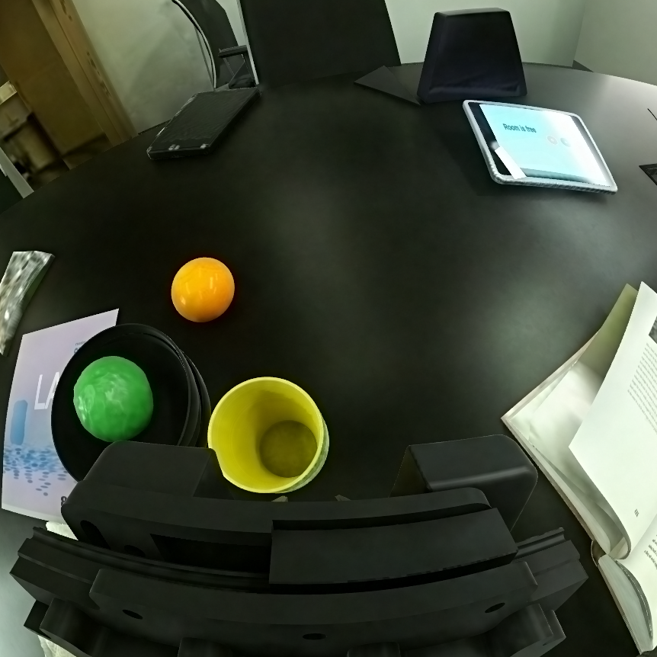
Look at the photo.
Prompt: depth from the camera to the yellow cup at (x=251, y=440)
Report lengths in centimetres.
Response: 27.0 cm.

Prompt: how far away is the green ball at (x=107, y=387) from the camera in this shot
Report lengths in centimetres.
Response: 24.6 cm.

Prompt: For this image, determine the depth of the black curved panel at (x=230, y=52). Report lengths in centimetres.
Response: 110.4 cm.

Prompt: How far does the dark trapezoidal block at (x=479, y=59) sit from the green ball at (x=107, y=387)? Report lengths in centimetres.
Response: 83.6 cm.

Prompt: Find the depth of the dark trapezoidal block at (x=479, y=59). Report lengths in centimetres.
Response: 51.4 cm.

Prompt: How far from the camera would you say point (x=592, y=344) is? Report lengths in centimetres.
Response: 30.5 cm.

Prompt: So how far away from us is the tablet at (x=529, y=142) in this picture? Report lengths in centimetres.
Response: 44.3 cm.

